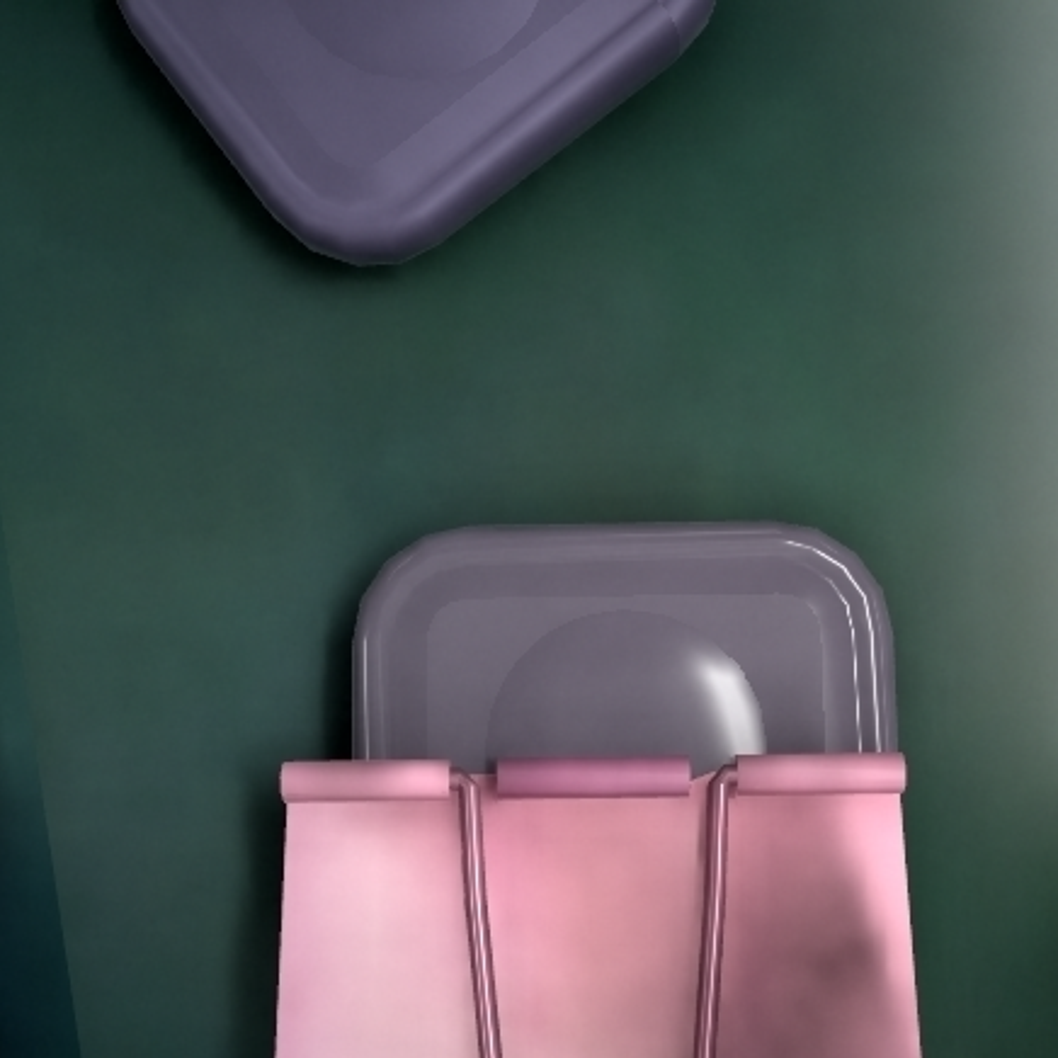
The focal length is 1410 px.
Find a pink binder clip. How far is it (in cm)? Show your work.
Location: (438, 1015)
Opposite edges: (277, 1004), (915, 994)
Size in pixels = sqrt((915 - 277)**2 + (1004 - 994)**2) = 638 px
True size ~ 5.2 cm
Depth = focal length * true size / size in pixels = 1410 * 5.2 / 638 = 11.5 cm
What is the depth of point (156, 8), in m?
0.12
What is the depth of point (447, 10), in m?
0.12
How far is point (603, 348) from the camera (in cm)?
13.2
